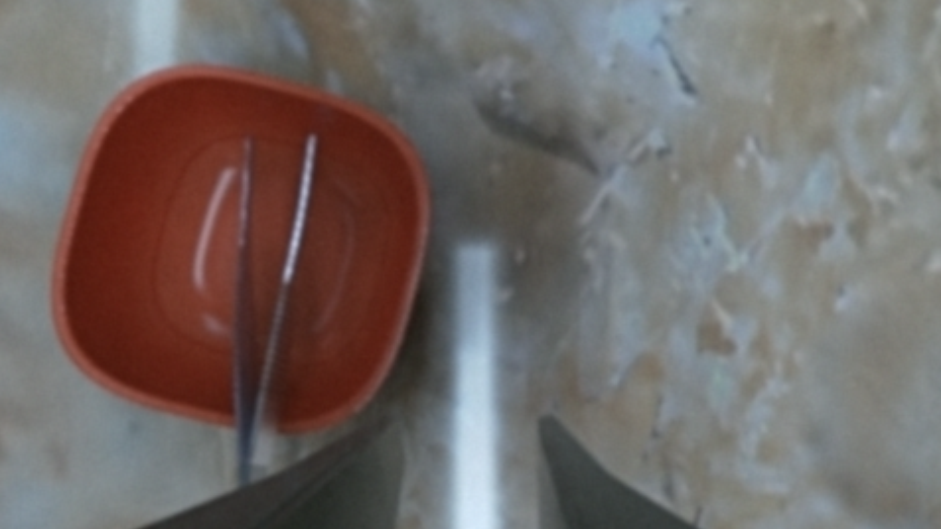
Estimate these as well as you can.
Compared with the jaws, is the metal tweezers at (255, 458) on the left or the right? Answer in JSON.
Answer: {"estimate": "left"}
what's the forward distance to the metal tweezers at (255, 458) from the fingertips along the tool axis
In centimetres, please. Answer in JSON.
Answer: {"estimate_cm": 3.5}
